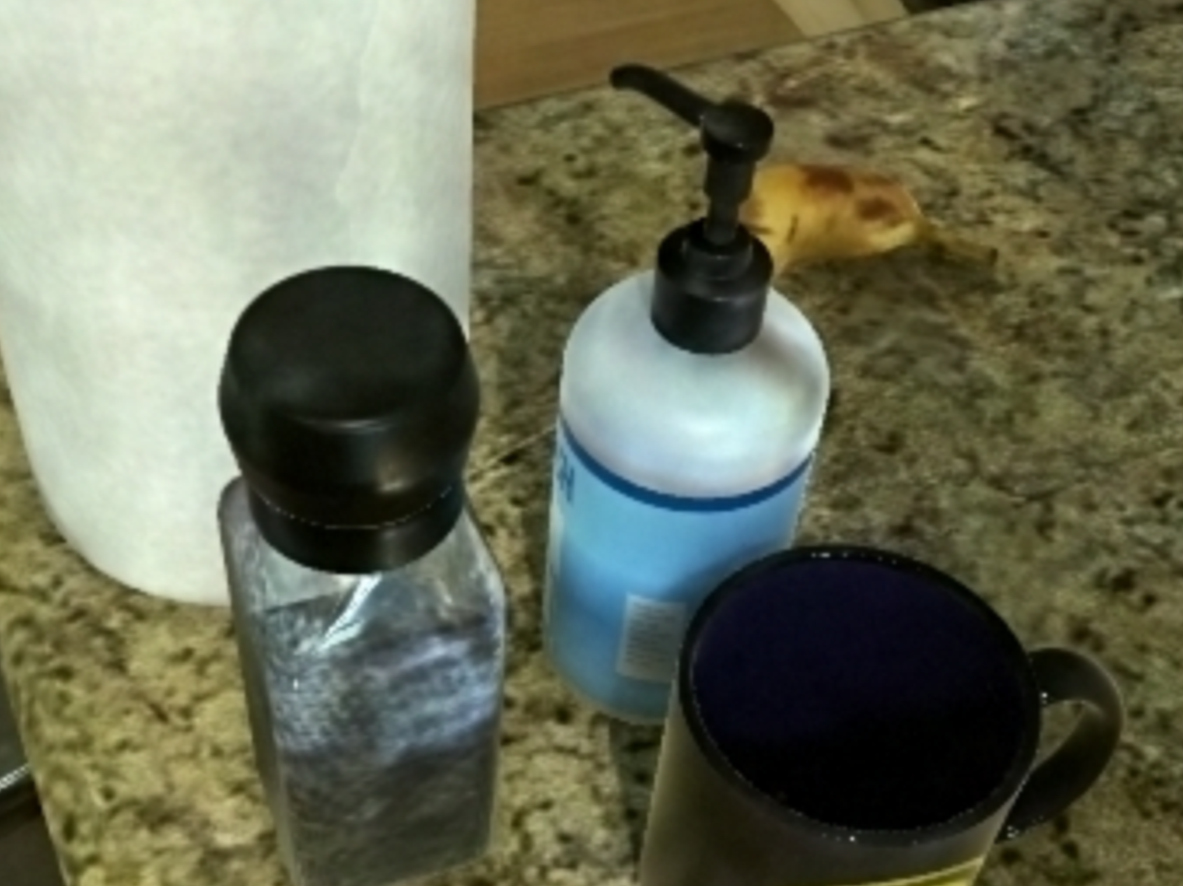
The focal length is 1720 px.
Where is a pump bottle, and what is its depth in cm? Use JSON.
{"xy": [670, 407], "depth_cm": 40.3}
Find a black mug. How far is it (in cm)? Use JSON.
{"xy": [894, 838], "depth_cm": 36.5}
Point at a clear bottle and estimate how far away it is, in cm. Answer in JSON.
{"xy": [362, 660], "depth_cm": 37.1}
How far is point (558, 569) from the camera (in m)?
0.469
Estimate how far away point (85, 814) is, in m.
0.468
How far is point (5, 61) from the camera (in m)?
0.373
